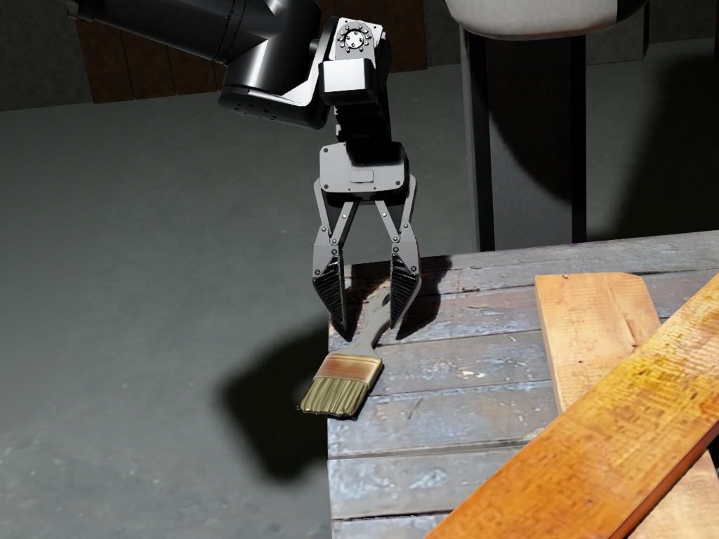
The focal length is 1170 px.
**Question:** I need to know which is nearer the camera, the grey handled paint brush at (350, 381) or the spot at (530, 458).
**Answer:** spot at (530, 458)

**Question:** Find the distance between the spot at (595, 311) and the camera. I need it in centimetres. Just the number.
**Answer:** 106.7

**Question:** Depth reading at the spot at (599, 366), in centimetres? Just the number.
**Answer:** 98.7

